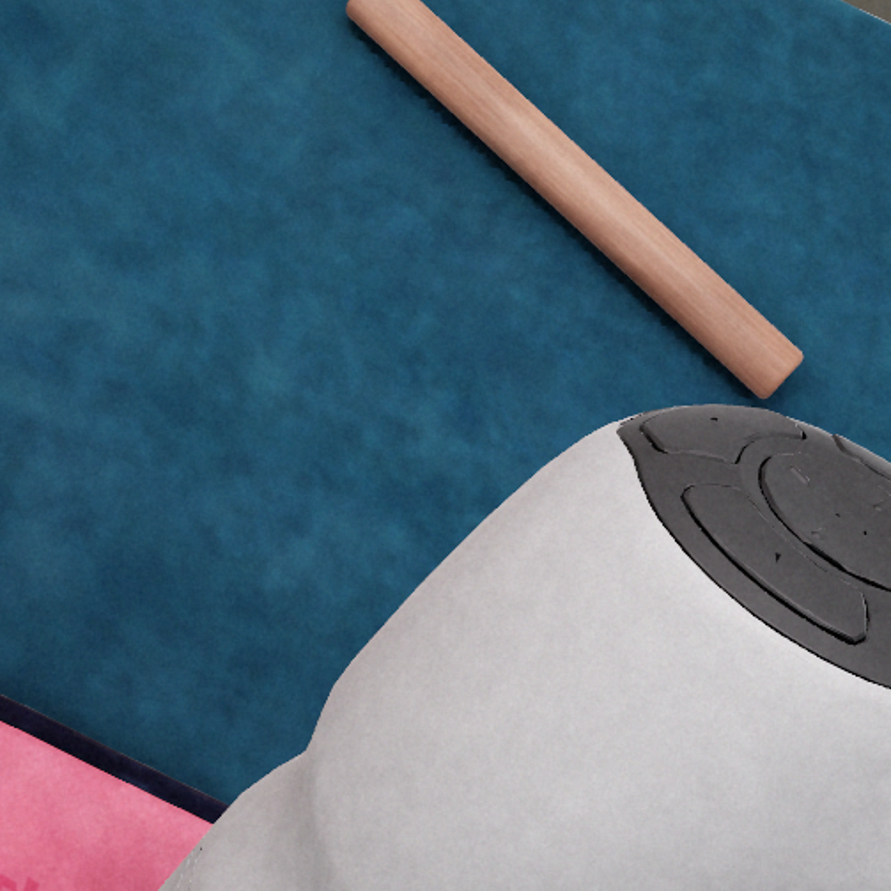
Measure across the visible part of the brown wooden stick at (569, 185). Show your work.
Physical size ~ 2.5 cm
Edge pixels: (551, 205), (593, 159)
Size in pixels = sqrt((593 - 551)**2 + (205 - 159)**2) = 62 px
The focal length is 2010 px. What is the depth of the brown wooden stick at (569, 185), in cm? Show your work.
Distance = focal length * physical size / size in pixels = 2010 * 2.5 / 62 = 81.0 cm
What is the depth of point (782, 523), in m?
0.305
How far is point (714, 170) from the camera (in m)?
0.862
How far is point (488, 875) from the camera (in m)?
0.294
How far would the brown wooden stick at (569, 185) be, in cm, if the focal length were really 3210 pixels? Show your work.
Distance = focal length * physical size / size in pixels = 3210 * 2.5 / 62 = 129.4 cm
